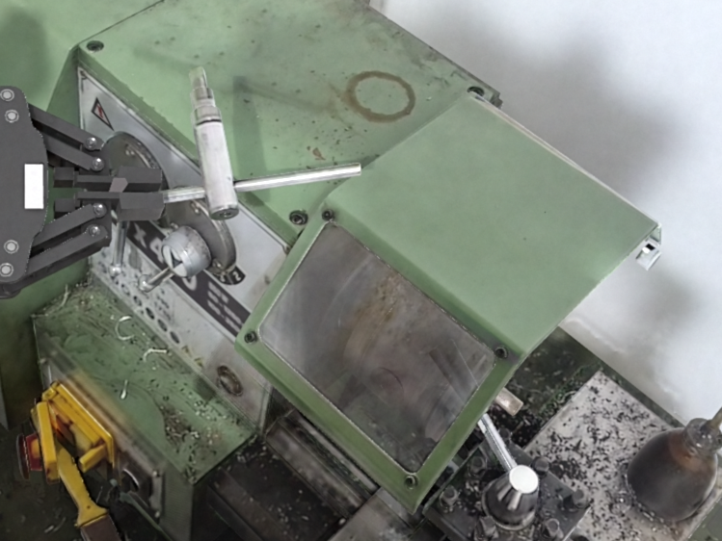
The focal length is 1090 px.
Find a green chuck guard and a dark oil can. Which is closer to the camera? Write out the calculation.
Green chuck guard: pixel (490, 202), depth ≈ 57.3 cm
Dark oil can: pixel (655, 482), depth ≈ 67.5 cm
Compare the depths: 57.3 < 67.5
Answer: green chuck guard
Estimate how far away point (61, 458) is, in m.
0.900
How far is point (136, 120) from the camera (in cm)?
65.3
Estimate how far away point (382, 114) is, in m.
0.650
